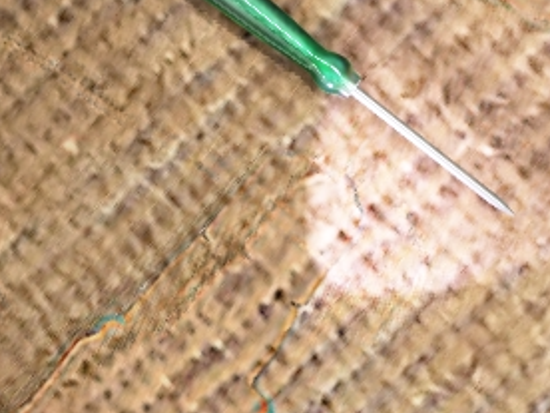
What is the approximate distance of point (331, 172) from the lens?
0.30m

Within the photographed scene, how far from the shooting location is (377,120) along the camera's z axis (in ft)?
0.99

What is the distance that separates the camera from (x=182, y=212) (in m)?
0.30

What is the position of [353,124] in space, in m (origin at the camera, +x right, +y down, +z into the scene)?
(0.030, -0.031, 0.302)

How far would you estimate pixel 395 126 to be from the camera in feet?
0.97

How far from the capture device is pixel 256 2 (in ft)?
0.93

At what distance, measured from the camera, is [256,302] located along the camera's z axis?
307 millimetres

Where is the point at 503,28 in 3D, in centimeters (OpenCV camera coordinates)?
(8.7, -6.7, 30.0)

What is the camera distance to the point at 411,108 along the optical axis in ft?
0.99

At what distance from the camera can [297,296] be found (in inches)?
12.09

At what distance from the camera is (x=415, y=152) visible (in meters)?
0.30

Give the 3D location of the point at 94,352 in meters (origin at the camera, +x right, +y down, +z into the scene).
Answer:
(-0.068, 0.054, 0.307)

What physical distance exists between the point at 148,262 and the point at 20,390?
2.60 inches

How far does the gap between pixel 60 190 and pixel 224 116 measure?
0.223 feet

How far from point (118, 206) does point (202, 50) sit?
0.07 meters
